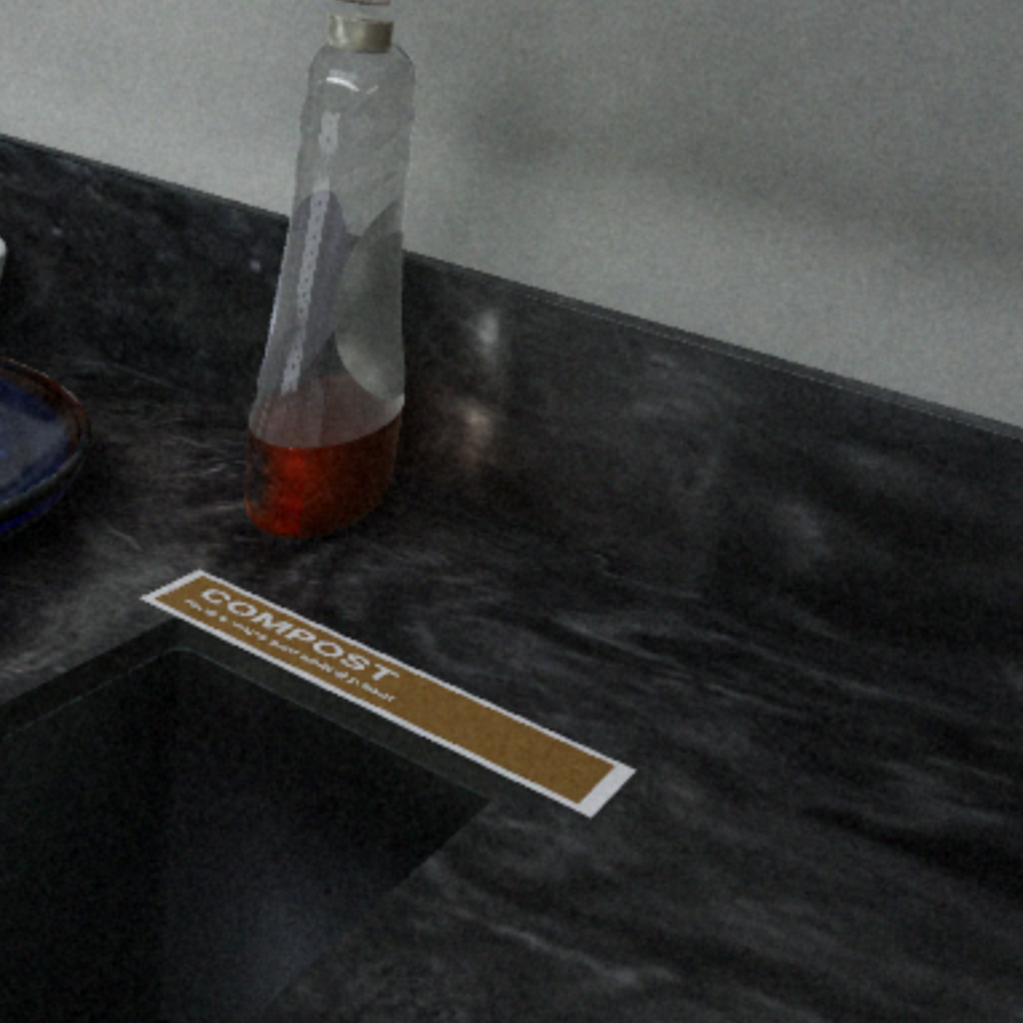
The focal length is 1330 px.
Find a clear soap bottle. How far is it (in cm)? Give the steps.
Location: (317, 341)
Edge pixels: (306, 538), (388, 18)
Span in pixels = sqrt((388 - 306)^2 + (538 - 18)^2) = 526 px
True span: about 20.2 cm
Distance from the camera = focal length * true span / span in pixels = 1330 * 20.2 / 526 = 51.1 cm
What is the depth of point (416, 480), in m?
0.623
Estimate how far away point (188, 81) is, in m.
0.641
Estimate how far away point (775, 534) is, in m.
0.532
